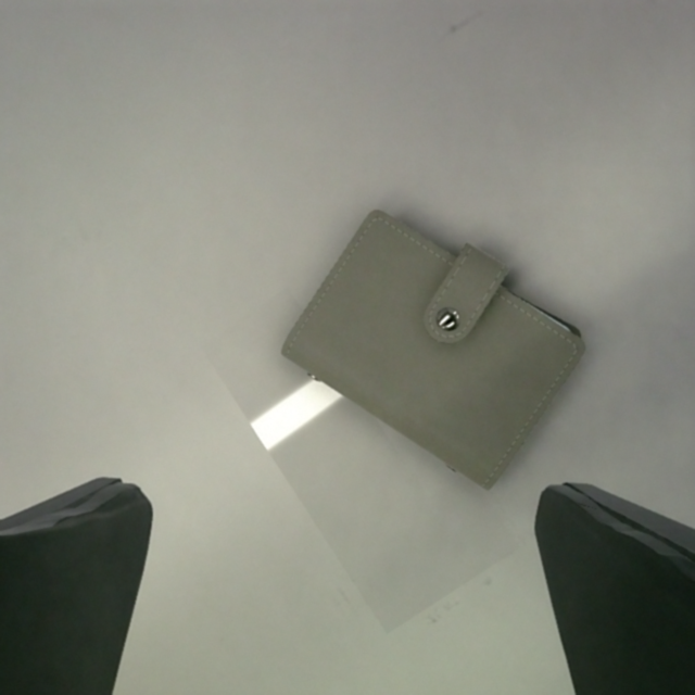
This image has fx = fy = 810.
Q: Which one's closer to the fingers, the card holder located at <464, 337> or the spot at pixel <89, 250>?
A. the spot at pixel <89, 250>
B. the card holder located at <464, 337>
A: B.
Q: Quick check: fingertips to the spot at pixel <471, 649>, along the approach axis, how far?
A. 0.132 m
B. 0.081 m
A: B.
Q: Tell me if the spot at pixel <471, 649> is further right than the fingers.
A. Yes
B. No
A: A.
